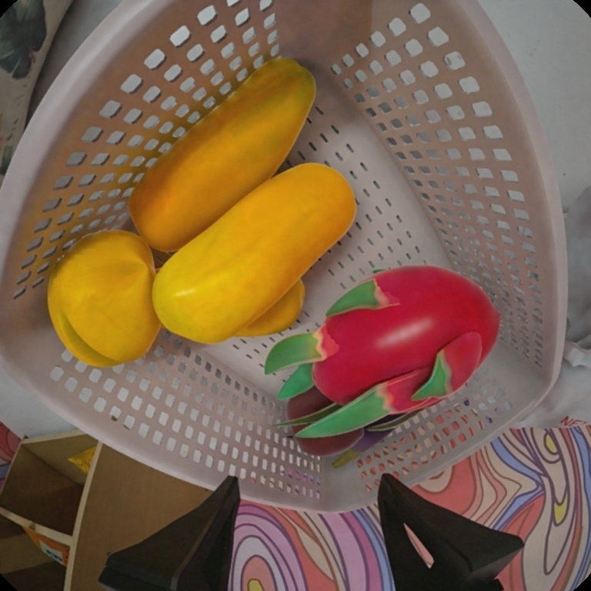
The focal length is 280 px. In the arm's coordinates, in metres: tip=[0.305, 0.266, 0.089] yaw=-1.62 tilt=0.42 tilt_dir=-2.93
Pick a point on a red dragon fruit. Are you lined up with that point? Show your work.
Red dragon fruit: at (438, 315)
Going straight down, the gripper lands at: (301, 436)
Error right in the image ≈ 0.069 m
Error up in the image ≈ 0.065 m
Image right, in the arm's axes = (cos(yaw), sin(yaw)) = (cos(-1.62), sin(-1.62)) = (-0.049, -0.999)
Image up, in the arm's axes = (-sin(yaw), cos(yaw)) = (0.999, -0.049)
Move = error right × image right + error up × image up = 0.069 × (-0.049, -0.999) + 0.065 × (0.999, -0.049) = (0.062, -0.072) m
Goal = tip + move = (0.305, 0.266) + (0.062, -0.072) = (0.367, 0.194) m
Distance to move = √(0.062² + (-0.072)²) = 0.095 m
Lined up (within 0.02 m)? 0.095 ≥ 0.02, so no
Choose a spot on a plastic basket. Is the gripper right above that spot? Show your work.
Plastic basket: at (527, 382)
Going straight down, the gripper lands at: (301, 436)
Error right in the image ≈ 0.208 m
Error up in the image ≈ -0.023 m, after correcting for the viewing angle (in raw pixels, the point is above the landing spot)
Image right, in the arm's axes = (cos(yaw), sin(yaw)) = (cos(-1.62), sin(-1.62)) = (-0.049, -0.999)
Image up, in the arm's axes = (-sin(yaw), cos(yaw)) = (0.999, -0.049)
Move = error right × image right + error up × image up = 0.208 × (-0.049, -0.999) + (-0.023) × (0.999, -0.049) = (-0.033, -0.207) m
Goal = tip + move = (0.305, 0.266) + (-0.033, -0.207) = (0.272, 0.059) m
Distance to move = √((-0.033)² + (-0.207)²) = 0.210 m
Lined up (within 0.02 m)? 0.210 ≥ 0.02, so no
